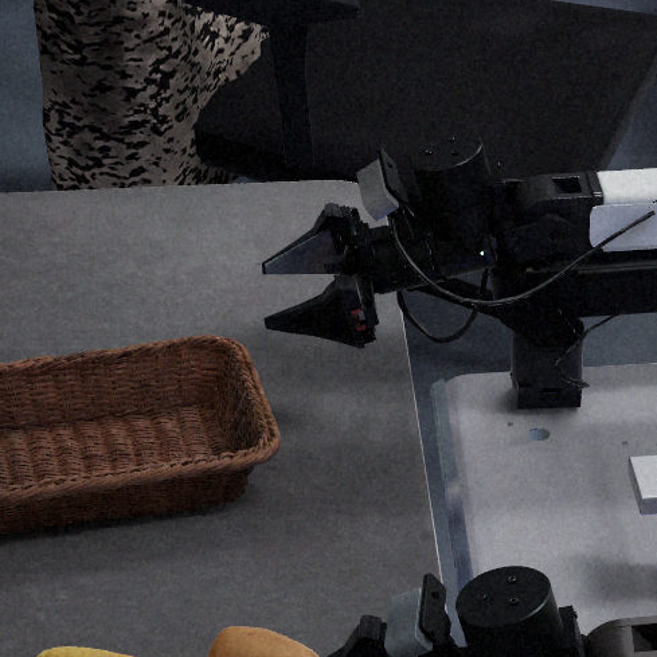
* **the spot at column 348, row 325 observed depth:** 217 centimeters.
* **the brown wicker basket at column 69, row 452 depth estimate:** 219 centimeters.
* **nearer to lens (the spot at column 495, row 110 / the spot at column 66, row 583):** The spot at column 66, row 583.
* **camera-to-spot at column 340, row 125 distance:** 339 centimeters.
* **est. distance the spot at column 340, row 125 to the brown wicker basket at column 69, row 452:** 128 centimeters.
* **camera depth of the spot at column 414, row 133:** 337 centimeters.
